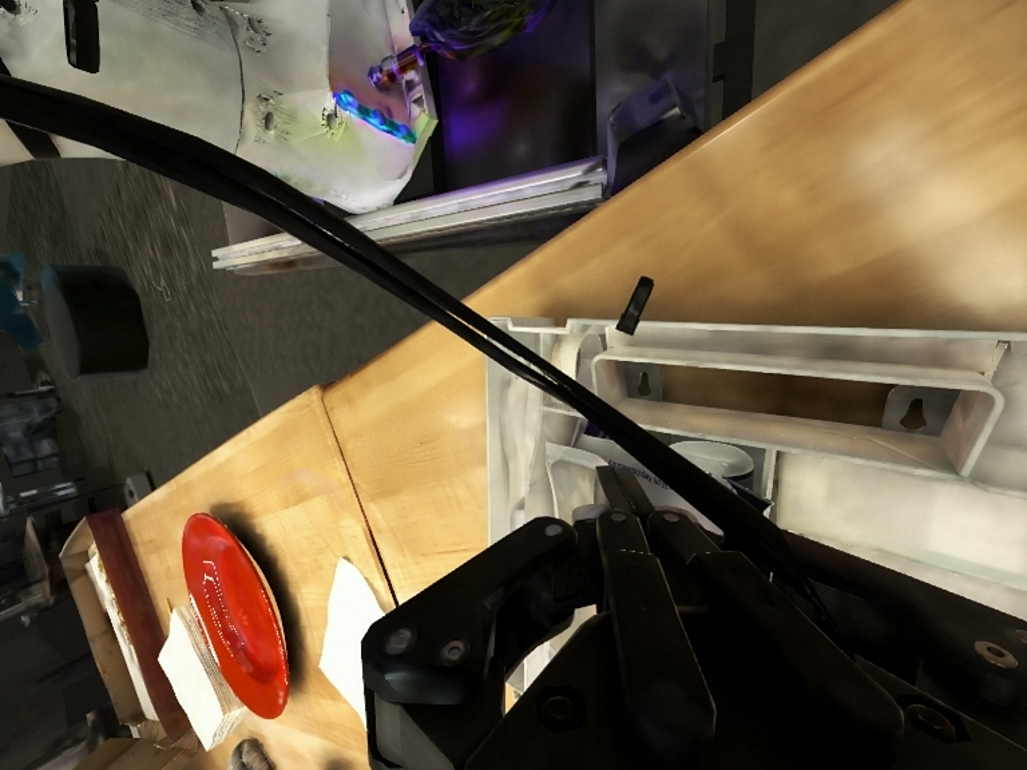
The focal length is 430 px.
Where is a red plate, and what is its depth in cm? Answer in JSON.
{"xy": [223, 602], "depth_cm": 58.6}
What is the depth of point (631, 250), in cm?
19.8
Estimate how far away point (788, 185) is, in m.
0.161
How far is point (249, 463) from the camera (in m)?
0.471
